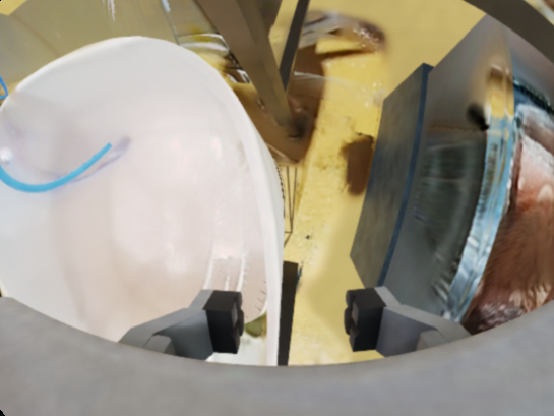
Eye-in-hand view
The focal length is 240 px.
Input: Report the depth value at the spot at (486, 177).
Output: 8.4 inches
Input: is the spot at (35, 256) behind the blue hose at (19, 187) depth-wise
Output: Yes
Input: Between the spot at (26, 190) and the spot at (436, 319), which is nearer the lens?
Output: The spot at (436, 319)
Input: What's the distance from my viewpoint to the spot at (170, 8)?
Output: 11.7 inches
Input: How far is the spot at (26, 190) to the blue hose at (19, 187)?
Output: 0.3 inches
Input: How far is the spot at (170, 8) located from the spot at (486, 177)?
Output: 21.3 inches
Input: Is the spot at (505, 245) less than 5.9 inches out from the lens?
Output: No
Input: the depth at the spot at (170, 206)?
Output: 11.2 inches
